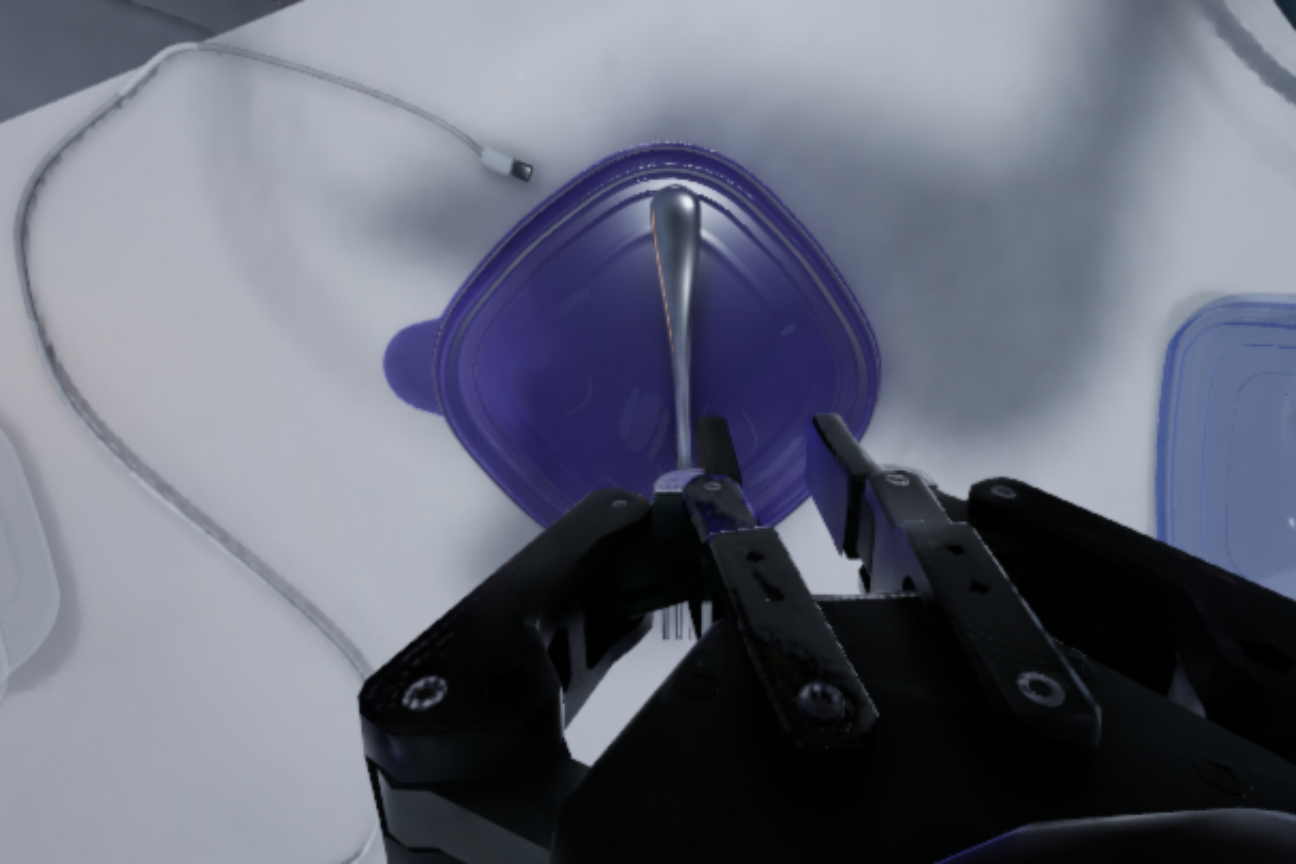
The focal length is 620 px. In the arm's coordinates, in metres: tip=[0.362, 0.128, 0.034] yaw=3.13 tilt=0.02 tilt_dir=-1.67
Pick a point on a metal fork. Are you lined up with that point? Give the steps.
Metal fork: at (670, 249)
Going straight down, the gripper lands at: (723, 352)
Gap right in the picture ≈ -0.024 m
Gap up in the picture ≈ 0.044 m
Picture right, in the arm's axes = (cos(yaw), sin(yaw)) = (cos(3.13), sin(3.13)) = (-1.000, 0.012)
Picture up, in the arm's axes = (-sin(yaw), cos(yaw)) = (-0.012, -1.000)
Move = gap right × picture right + gap up × picture up = -0.024 × (-1.000, 0.012) + 0.044 × (-0.012, -1.000) = (0.023, -0.044) m
Goal = tip + move = (0.362, 0.128) + (0.023, -0.044) = (0.385, 0.084) m
Distance to move = √(0.023² + (-0.044)²) = 0.050 m
Lined up (within 0.02 m)? 0.050 ≥ 0.02, so no
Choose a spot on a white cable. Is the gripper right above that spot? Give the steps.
White cable: at (505, 163)
Going straight down, the gripper lands at: (723, 352)
Gap right in the picture ≈ -0.086 m
Gap up in the picture ≈ 0.076 m
Picture right, in the arm's axes = (cos(yaw), sin(yaw)) = (cos(3.13), sin(3.13)) = (-1.000, 0.012)
Picture up, in the arm's axes = (-sin(yaw), cos(yaw)) = (-0.012, -1.000)
Move = gap right × picture right + gap up × picture up = -0.086 × (-1.000, 0.012) + 0.076 × (-0.012, -1.000) = (0.085, -0.077) m
Goal = tip + move = (0.362, 0.128) + (0.085, -0.077) = (0.447, 0.051) m
Distance to move = √(0.085² + (-0.077)²) = 0.115 m
Lined up (within 0.02 m)? 0.115 ≥ 0.02, so no
